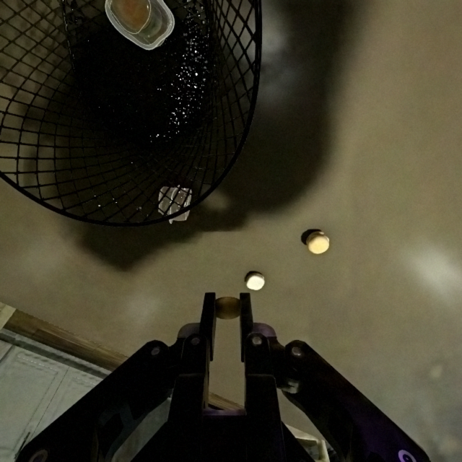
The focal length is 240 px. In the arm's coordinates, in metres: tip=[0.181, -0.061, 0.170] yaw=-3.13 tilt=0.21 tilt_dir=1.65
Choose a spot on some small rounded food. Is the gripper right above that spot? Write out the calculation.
Small rounded food: at (259, 283)
Where the gripper would land: (227, 212)
Gap right in the image ≈ 0.042 m
Gap up in the image ≈ -0.101 m
Image right, in the arm's axes = (cos(yaw), sin(yaw)) = (cos(-3.13), sin(-3.13)) = (-1.000, -0.012)
Image up, in the arm's axes = (-sin(yaw), cos(yaw)) = (0.012, -1.000)
Move = gap right · image right + gap up · image up = 0.042 · (-1.000, -0.012) + (-0.101) · (0.012, -1.000) = (-0.043, 0.100) m
New position = tip + move = (0.181, -0.061) + (-0.043, 0.100) = (0.138, 0.039) m
Distance to move = √((-0.043)² + 0.100²) = 0.109 m
Lined up (within 0.02 m)? 0.109 ≥ 0.02, so no
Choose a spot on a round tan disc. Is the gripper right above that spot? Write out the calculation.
Round tan disc: at (317, 243)
Where the gripper would land: (227, 212)
Gap right in the image ≈ 0.103 m
Gap up in the image ≈ -0.028 m
Image right, in the arm's axes = (cos(yaw), sin(yaw)) = (cos(-3.13), sin(-3.13)) = (-1.000, -0.012)
Image up, in the arm's axes = (-sin(yaw), cos(yaw)) = (0.012, -1.000)
Move = gap right · image right + gap up · image up = 0.103 · (-1.000, -0.012) + (-0.028) · (0.012, -1.000) = (-0.103, 0.027) m
New position = tip + move = (0.181, -0.061) + (-0.103, 0.027) = (0.078, -0.034) m
Distance to move = √((-0.103)² + 0.027²) = 0.106 m
Lined up (within 0.02 m)? 0.106 ≥ 0.02, so no
